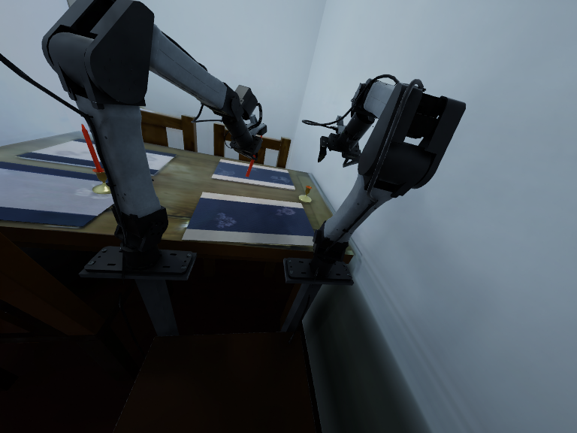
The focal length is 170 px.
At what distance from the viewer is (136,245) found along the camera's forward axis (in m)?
0.36

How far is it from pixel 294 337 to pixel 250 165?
0.68 m

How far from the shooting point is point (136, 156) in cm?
30.1

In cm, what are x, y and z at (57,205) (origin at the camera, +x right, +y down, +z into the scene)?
(-68.0, -3.2, 51.2)

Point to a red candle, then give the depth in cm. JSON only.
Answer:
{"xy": [98, 165], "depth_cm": 57.0}

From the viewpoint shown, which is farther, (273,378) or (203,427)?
(273,378)

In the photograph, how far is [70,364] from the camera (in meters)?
0.77

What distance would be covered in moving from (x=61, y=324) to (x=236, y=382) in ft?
1.61

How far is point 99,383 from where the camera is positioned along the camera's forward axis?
2.450ft

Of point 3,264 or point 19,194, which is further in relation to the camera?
point 19,194

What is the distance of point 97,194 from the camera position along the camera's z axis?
59.0 centimetres

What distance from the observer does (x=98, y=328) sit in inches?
20.94

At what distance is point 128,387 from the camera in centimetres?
75.7

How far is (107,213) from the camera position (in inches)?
21.18

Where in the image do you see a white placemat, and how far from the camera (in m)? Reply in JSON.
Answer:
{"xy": [73, 149], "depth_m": 0.789}

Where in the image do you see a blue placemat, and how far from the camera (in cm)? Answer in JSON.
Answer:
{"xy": [242, 211], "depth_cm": 70.1}

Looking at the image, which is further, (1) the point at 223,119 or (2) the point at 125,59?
(1) the point at 223,119

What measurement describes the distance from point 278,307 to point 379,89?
124.7 cm

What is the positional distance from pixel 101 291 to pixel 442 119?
1.04 m

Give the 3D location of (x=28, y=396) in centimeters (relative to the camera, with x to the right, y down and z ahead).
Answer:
(-101.5, 70.4, 68.1)
